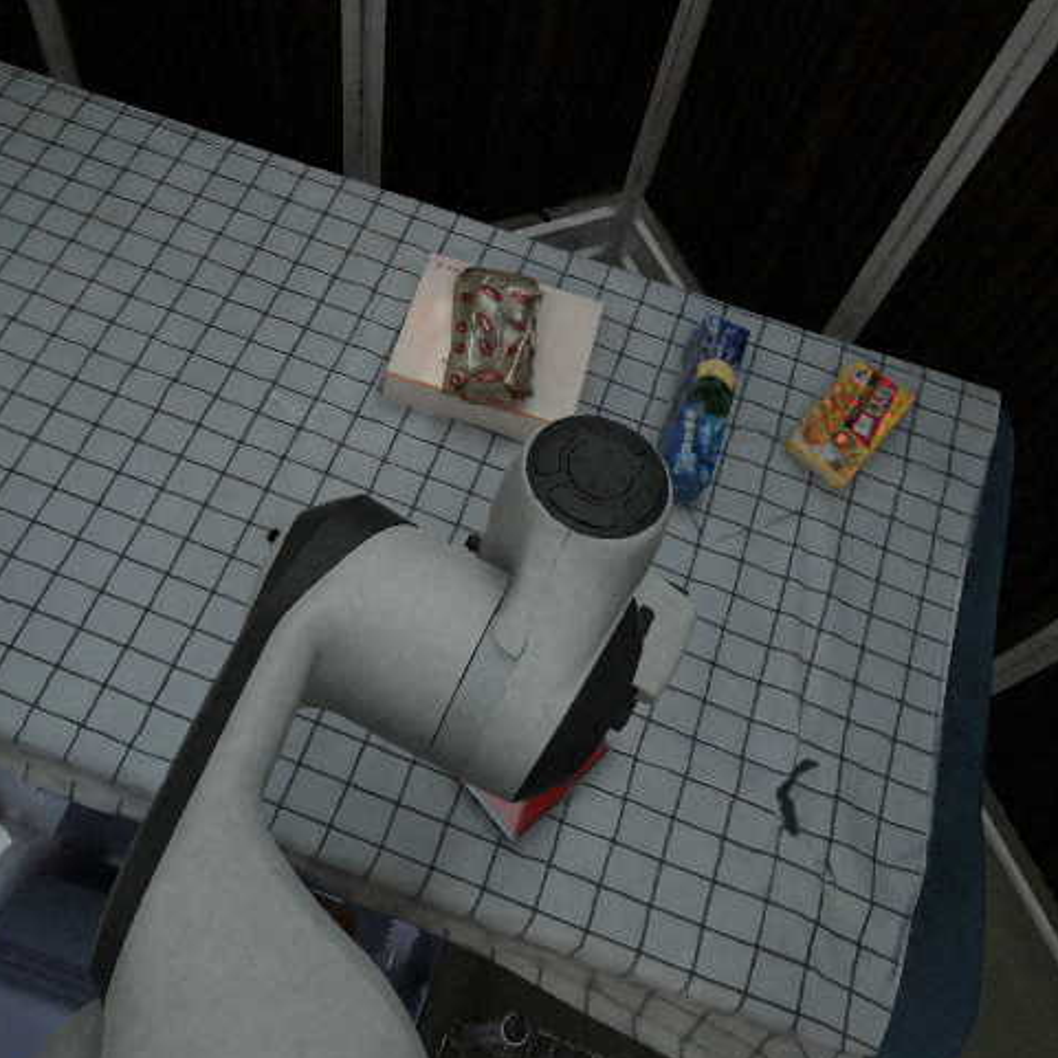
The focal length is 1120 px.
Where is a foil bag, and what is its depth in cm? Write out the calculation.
Location: (478, 372)
Edge pixels: (451, 332), (533, 342)
Span in pixels = √((533 - 451)² + (342 - 332)²) = 83 px
Actual span ≈ 8.9 cm
Depth = focal length · actual span / span in pixels = 1120 · 8.9 / 83 = 120.1 cm
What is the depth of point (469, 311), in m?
1.182
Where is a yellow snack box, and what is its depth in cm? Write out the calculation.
Location: (845, 412)
Edge pixels: (820, 396), (877, 443)
Span in pixels = √((877 - 820)² + (443 - 396)²) = 74 px
Actual span ≈ 8.0 cm
Depth = focal length · actual span / span in pixels = 1120 · 8.0 / 74 = 121.1 cm
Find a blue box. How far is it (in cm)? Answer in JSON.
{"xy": [700, 427], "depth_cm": 116.8}
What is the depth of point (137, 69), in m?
1.717
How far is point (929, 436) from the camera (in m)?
1.261
